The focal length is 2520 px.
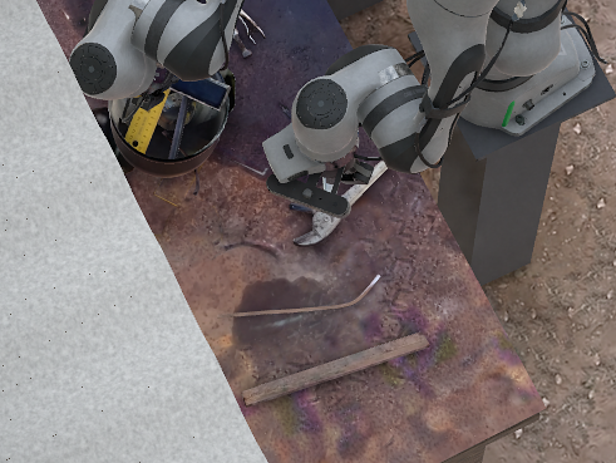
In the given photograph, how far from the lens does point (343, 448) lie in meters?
3.62

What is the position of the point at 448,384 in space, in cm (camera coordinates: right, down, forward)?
(20.3, 22.1, 365.3)

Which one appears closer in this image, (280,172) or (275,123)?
(280,172)

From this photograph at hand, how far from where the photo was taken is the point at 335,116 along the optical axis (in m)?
3.33

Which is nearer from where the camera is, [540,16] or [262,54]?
[540,16]

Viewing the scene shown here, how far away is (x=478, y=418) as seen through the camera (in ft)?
11.93

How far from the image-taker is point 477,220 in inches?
165.46

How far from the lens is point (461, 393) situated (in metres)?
3.65

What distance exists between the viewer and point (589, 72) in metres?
3.79

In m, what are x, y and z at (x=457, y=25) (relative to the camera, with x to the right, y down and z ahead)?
(0.189, -0.261, 3.204)

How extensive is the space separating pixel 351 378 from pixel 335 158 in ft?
1.23

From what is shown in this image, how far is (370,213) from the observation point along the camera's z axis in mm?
3741

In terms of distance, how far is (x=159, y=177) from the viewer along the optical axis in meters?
3.76

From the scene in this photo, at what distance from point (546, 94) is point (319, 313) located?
47.6 centimetres

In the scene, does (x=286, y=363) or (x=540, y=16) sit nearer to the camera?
(x=540, y=16)

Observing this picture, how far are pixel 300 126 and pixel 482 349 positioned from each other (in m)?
0.51

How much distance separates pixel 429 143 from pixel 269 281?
45.7cm

